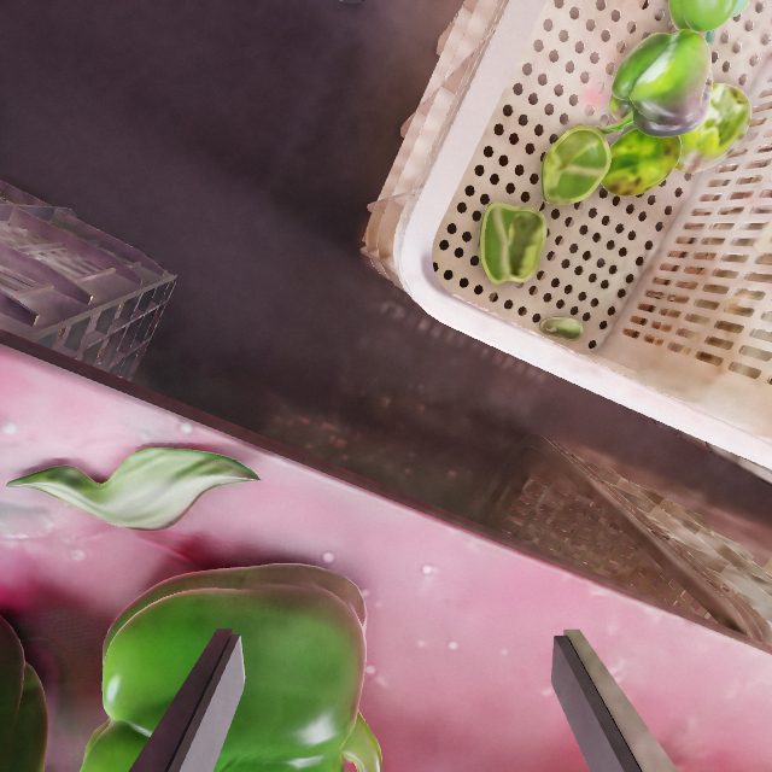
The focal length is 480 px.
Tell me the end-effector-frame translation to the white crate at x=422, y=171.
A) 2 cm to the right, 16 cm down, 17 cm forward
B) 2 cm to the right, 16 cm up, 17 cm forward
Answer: B)
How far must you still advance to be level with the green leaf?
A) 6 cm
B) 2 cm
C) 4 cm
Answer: A)
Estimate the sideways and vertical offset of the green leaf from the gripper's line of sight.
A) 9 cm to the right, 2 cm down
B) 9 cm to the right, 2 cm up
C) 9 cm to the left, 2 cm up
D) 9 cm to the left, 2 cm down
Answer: C)
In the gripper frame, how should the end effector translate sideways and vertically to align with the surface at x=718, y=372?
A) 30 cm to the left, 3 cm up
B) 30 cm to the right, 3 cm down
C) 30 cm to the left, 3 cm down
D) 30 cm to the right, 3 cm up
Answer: D)
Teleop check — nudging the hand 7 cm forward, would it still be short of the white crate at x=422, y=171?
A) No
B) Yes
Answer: B)
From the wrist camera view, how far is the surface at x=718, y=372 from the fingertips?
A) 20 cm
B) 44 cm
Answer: B)
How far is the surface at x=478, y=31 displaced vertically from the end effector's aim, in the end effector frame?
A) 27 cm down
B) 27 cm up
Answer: B)
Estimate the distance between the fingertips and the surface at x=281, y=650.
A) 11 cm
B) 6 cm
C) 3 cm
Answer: B)
